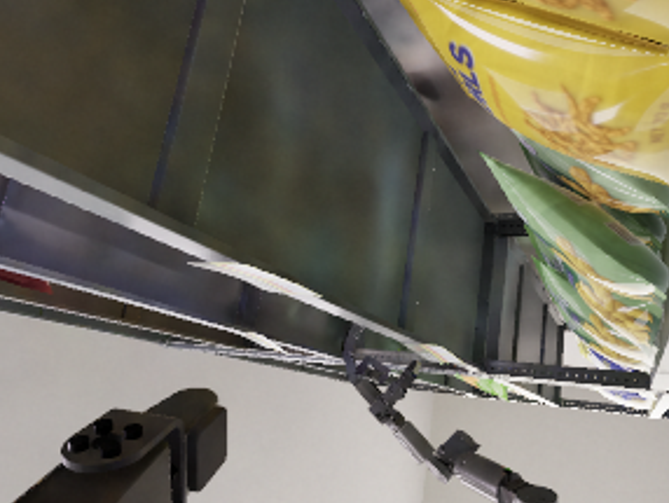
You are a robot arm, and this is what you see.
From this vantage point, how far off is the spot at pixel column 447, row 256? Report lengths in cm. I'd estimate 93.2 cm.
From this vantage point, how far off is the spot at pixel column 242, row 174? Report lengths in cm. I'd estimate 48.5 cm.
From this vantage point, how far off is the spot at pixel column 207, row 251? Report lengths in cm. I'd estimate 40.9 cm.
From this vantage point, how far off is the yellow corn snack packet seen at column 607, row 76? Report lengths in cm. I'd estimate 21.9 cm.
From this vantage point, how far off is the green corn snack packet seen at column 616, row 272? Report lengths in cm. I'd estimate 36.3 cm.
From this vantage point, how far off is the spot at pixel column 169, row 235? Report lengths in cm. I'd estimate 38.3 cm.
